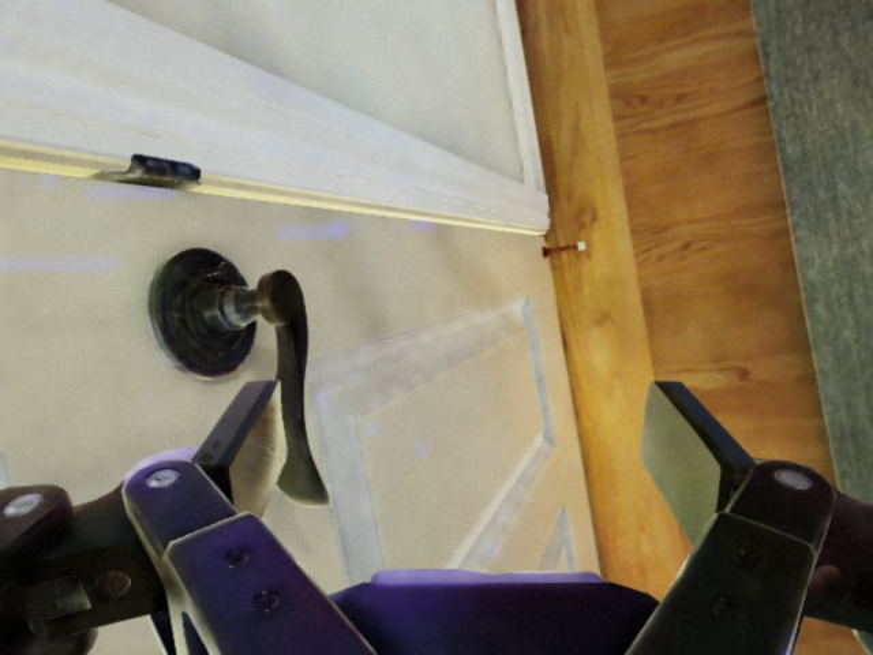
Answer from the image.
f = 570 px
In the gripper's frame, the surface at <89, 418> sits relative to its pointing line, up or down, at 41 millimetres down.
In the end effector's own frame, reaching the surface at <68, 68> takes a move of 154 millimetres left, 91 millimetres up and 114 millimetres forward.
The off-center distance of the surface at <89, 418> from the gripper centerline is 144 millimetres left.
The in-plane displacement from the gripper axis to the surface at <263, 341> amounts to 105 millimetres left and 46 millimetres down.
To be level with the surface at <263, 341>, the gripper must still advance 171 millimetres.
